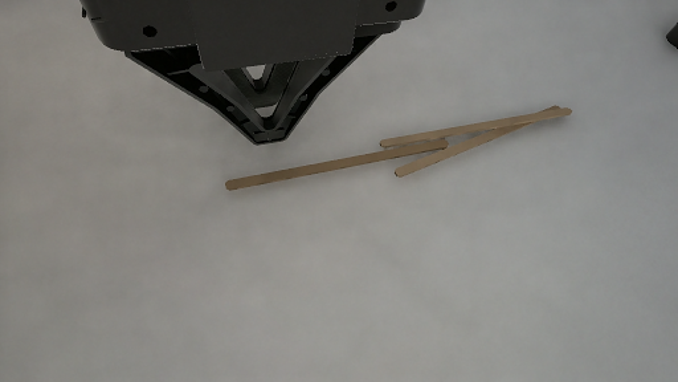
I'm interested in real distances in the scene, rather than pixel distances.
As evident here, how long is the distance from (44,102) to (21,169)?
0.129 feet

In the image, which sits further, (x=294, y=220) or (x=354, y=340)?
(x=294, y=220)

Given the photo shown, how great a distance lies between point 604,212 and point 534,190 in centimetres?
3.3

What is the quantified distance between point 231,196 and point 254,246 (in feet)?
0.09

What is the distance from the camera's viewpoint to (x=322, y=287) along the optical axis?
16.5 centimetres

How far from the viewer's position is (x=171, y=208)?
0.18 meters

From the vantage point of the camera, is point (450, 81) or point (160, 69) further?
point (450, 81)

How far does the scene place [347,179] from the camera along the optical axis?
194mm

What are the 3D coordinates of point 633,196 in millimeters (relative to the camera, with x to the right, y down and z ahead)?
(143, 3, 206)

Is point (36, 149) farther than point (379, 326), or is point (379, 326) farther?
point (36, 149)

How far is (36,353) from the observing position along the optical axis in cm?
14.2

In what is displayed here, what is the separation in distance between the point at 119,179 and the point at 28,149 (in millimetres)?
44

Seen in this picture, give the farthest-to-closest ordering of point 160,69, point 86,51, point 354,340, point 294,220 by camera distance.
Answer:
point 86,51
point 294,220
point 354,340
point 160,69

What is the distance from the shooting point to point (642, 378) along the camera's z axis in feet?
0.52

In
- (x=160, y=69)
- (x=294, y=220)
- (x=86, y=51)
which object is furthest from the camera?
(x=86, y=51)

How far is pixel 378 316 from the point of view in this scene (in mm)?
160

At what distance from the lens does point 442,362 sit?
153 mm

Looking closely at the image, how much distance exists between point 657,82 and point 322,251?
0.776 ft

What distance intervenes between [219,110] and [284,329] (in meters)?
0.08

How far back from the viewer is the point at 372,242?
0.584 ft

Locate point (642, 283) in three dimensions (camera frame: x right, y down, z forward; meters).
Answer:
(0.129, 0.039, 0.180)

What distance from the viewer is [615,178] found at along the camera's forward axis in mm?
212

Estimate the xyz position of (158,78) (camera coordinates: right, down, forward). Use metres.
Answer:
(-0.093, -0.057, 0.218)
